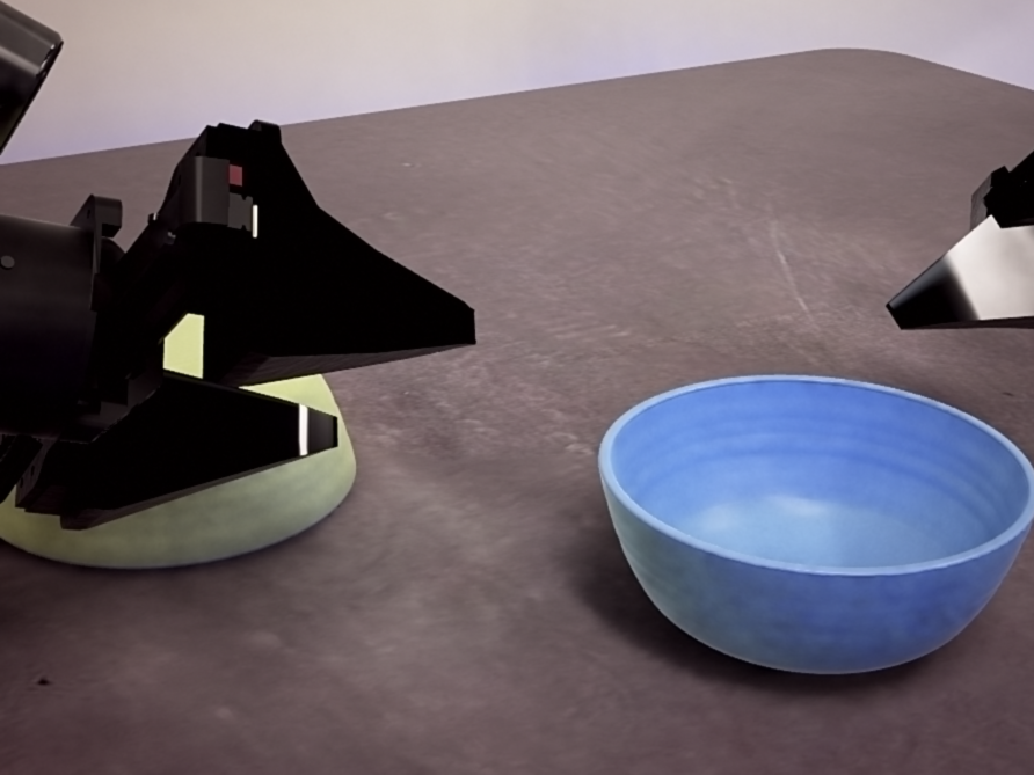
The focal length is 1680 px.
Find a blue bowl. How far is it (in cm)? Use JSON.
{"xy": [780, 472], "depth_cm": 58.3}
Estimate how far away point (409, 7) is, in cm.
110.7
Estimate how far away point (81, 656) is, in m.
0.512
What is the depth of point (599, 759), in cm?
47.2
